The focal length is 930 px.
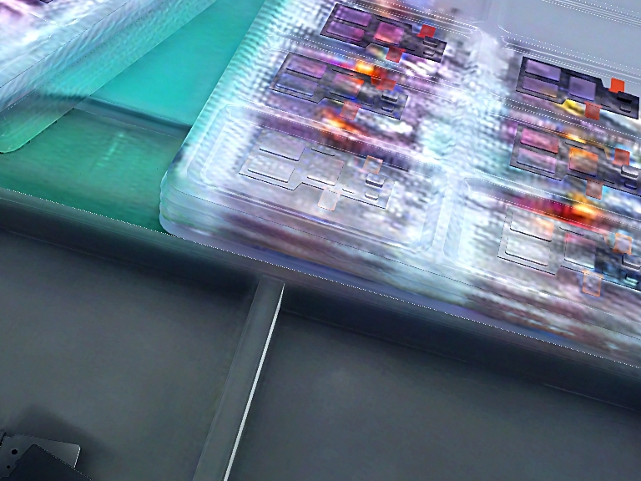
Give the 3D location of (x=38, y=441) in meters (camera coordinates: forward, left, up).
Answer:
(0.450, 0.136, -0.097)

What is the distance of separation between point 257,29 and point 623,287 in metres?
0.324

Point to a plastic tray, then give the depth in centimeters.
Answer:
(446, 176), 61.3 centimeters

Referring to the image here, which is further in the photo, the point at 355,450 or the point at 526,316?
the point at 526,316

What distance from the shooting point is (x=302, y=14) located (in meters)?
0.734

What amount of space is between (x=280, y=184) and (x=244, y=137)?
0.165ft

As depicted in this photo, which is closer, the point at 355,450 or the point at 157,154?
the point at 355,450

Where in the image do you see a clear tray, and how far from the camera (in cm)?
(128,14), 68.1 cm

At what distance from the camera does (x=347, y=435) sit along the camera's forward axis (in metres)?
0.491

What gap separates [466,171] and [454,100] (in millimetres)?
85

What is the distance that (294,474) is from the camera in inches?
18.50

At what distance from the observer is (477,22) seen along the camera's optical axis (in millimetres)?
758

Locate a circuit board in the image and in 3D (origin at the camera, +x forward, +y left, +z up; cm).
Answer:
(532, 73), at (72.4, -16.4, 13.0)

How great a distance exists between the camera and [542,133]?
0.670 metres

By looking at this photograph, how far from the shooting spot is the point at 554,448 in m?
0.507

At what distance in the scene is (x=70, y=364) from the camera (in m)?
0.495

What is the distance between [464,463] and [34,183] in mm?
321

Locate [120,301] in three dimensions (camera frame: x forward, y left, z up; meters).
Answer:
(0.531, 0.113, -0.034)

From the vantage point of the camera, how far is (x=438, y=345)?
53.7 cm

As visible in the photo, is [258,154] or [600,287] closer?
[600,287]
